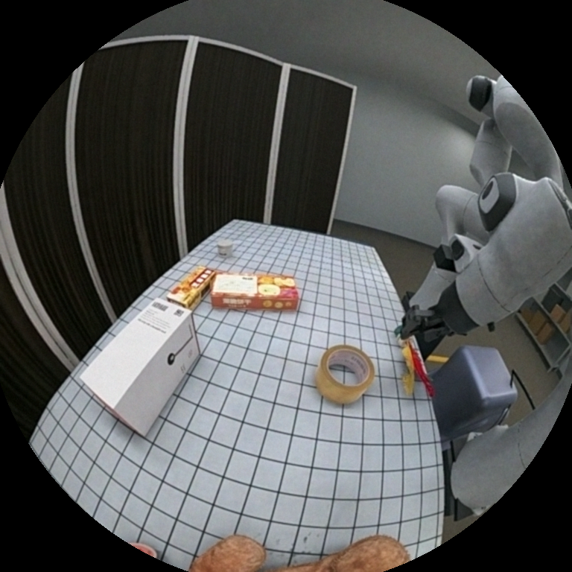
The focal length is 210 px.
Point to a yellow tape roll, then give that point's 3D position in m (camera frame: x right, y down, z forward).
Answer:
[353,357], at (0.125, 0.133, 0.357)

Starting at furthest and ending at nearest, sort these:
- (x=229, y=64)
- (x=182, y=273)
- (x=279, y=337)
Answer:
(x=229, y=64), (x=182, y=273), (x=279, y=337)

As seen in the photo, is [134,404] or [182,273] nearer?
[134,404]

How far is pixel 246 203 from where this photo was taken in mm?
1229

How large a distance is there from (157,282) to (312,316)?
435 millimetres

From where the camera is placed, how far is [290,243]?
2.711ft

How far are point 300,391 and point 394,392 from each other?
0.611 ft

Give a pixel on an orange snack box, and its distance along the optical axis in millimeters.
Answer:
(231,296), 448 millimeters

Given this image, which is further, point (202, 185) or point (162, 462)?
point (202, 185)

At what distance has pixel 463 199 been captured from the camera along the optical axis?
0.354 m

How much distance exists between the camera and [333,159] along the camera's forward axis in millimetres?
1281

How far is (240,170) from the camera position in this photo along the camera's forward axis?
107.0 centimetres

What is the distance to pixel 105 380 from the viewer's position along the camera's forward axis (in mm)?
173

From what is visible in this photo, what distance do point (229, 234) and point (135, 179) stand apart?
1.869 ft

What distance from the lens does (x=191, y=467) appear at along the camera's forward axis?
0.189 metres

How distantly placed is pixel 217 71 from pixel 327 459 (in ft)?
4.730

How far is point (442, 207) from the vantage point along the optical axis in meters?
0.427

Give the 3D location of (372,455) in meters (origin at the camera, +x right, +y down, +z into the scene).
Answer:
(0.134, 0.263, 0.228)

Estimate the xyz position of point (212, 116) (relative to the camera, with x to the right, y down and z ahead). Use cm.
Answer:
(-37.2, -86.0, 76.4)
